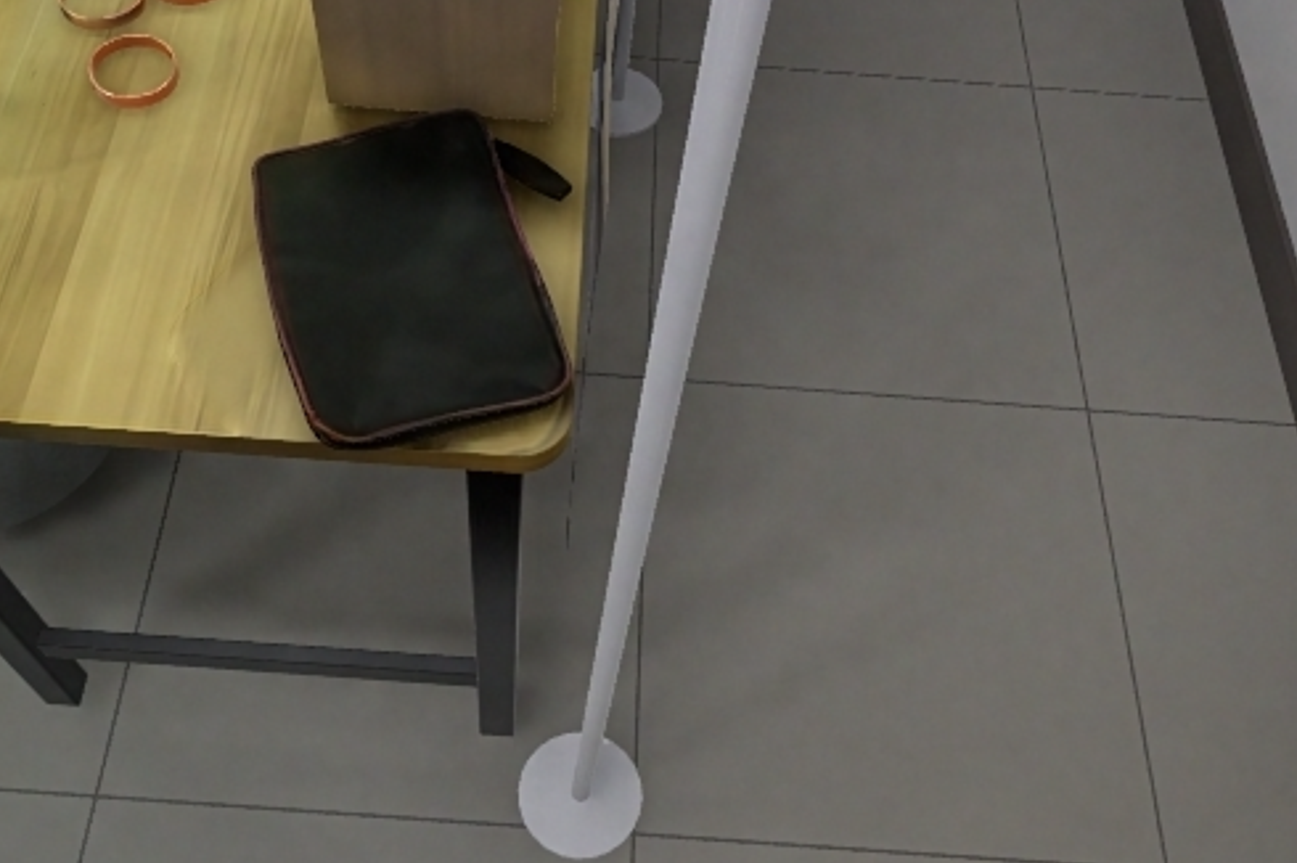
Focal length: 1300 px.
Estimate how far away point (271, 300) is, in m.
0.878
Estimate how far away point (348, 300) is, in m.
0.888
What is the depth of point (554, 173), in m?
0.970
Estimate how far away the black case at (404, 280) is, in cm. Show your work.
True span: about 18.4 cm
Edges: (272, 314), (528, 250)
Apparent span = sqrt((528 - 272)^2 + (314 - 250)^2) = 264 px
Distance from the camera = focal length * true span / apparent span = 1300 * 18.4 / 264 = 90.6 cm
